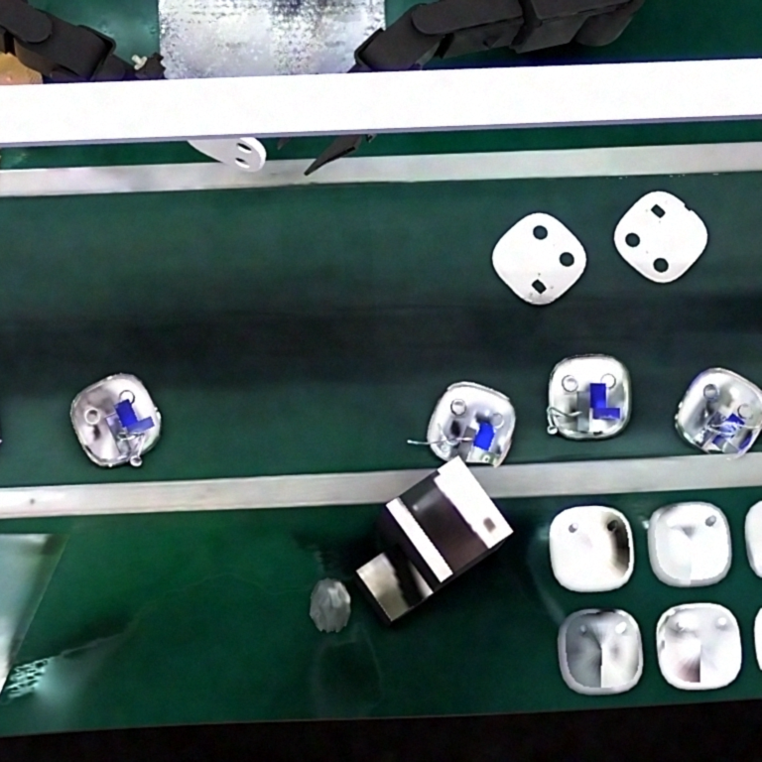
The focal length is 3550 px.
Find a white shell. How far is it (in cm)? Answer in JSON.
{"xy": [600, 654], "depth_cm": 459.0}
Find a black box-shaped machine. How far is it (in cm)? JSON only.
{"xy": [424, 527], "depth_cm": 447.8}
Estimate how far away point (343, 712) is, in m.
4.562
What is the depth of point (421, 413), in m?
4.677
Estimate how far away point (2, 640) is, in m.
4.546
